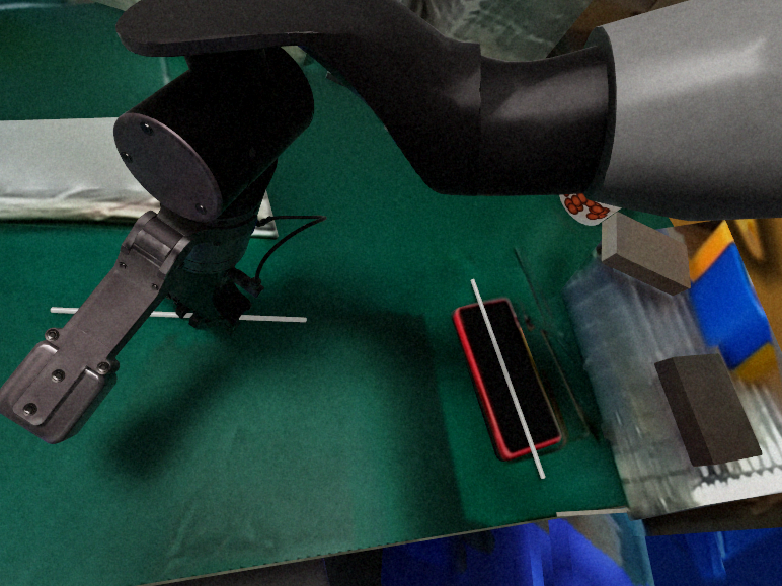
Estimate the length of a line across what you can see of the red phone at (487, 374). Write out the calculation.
Actual span ≈ 16.4 cm
Endpoints: (464, 305), (515, 458)
Span in pixels = √((515 − 464)² + (458 − 305)²) = 161 px
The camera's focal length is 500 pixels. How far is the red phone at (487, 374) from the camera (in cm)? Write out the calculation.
Distance = focal length × actual span ÷ span in pixels = 500 × 16.4 ÷ 161 = 50.9 cm
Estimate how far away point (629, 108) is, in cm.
18.1
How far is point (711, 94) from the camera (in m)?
0.171
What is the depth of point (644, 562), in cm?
65.7
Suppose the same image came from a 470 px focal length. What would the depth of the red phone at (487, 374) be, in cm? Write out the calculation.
Distance = focal length × actual span ÷ span in pixels = 470 × 16.4 ÷ 161 = 47.9 cm
